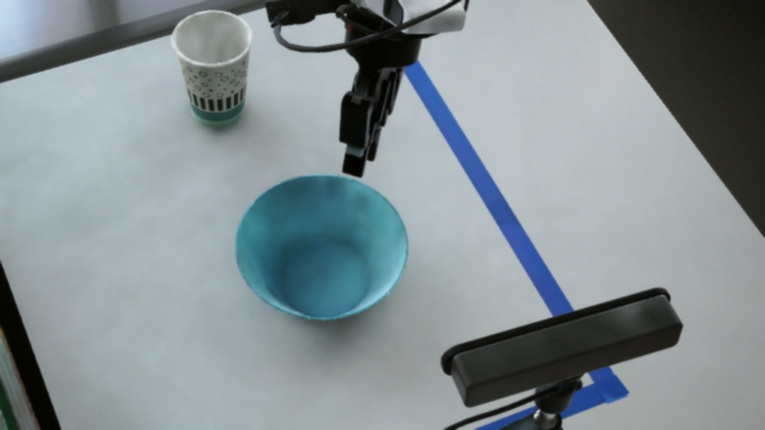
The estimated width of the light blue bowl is 0.17 m.
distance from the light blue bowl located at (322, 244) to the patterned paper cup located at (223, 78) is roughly 0.21 m
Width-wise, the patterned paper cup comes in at 0.07 m.
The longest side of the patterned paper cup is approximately 0.13 m.
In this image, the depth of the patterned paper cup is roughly 1.47 m.
